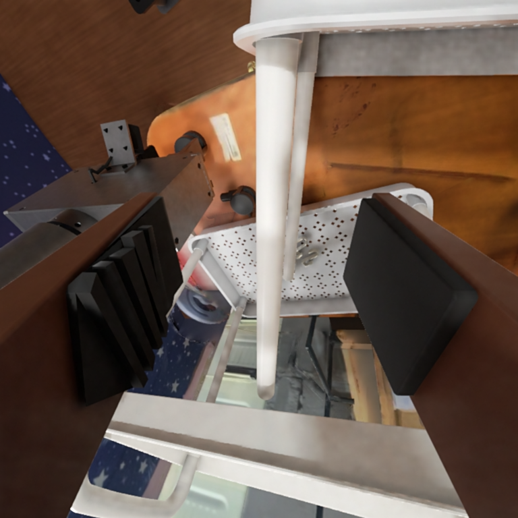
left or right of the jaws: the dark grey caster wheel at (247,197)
left
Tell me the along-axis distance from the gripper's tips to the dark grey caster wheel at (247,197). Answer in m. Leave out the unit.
0.277
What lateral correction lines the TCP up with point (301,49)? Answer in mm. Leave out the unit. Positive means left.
-34
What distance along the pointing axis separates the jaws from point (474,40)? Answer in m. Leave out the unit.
0.225
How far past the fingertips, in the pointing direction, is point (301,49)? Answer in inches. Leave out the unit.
8.9
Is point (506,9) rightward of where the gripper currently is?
Yes
